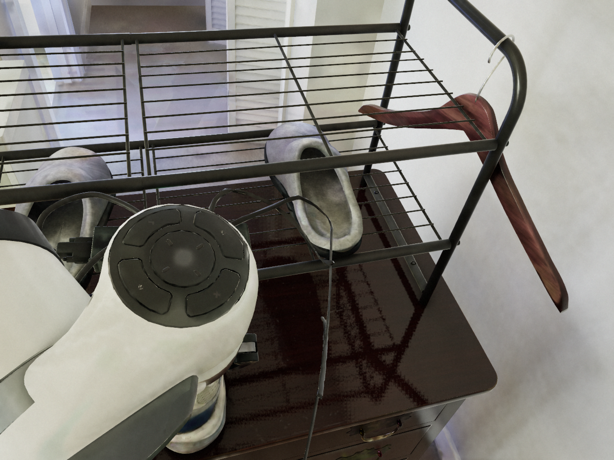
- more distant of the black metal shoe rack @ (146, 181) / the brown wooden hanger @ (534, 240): The brown wooden hanger
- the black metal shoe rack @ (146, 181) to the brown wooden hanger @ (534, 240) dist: 43.3 cm
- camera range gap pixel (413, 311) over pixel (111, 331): 55.7 cm
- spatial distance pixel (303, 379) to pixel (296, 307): 11.9 cm
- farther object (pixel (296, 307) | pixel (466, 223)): Pixel (296, 307)
